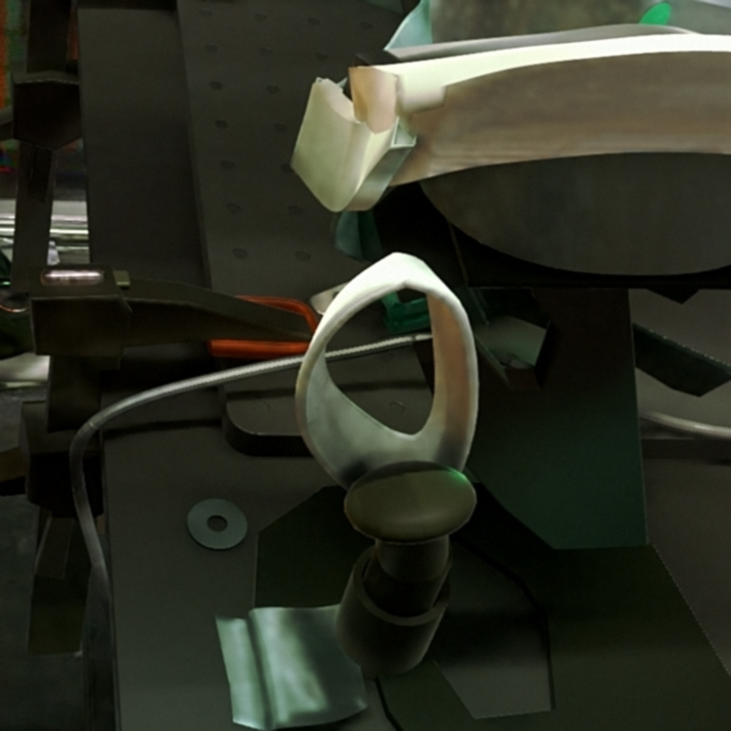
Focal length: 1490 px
Q: The washer near (x=214, y=508) is how far from the camera?
a. 0.335 meters
b. 0.521 meters
A: b
Q: What depth would a depth sensor at the camera report for the surface at (x=95, y=589)?
a. 2.565 meters
b. 1.351 meters
A: b
Q: Compare the depth of the surface at (x=549, y=540) and the surface at (x=5, y=261). Which is farther?
a. the surface at (x=5, y=261)
b. the surface at (x=549, y=540)
A: a
Q: Say the depth of the surface at (x=253, y=169).
a. 0.626 meters
b. 1.793 meters
c. 1.059 meters
A: a
Q: Say the depth of the surface at (x=135, y=245).
a. 0.425 meters
b. 0.601 meters
c. 0.849 meters
A: b
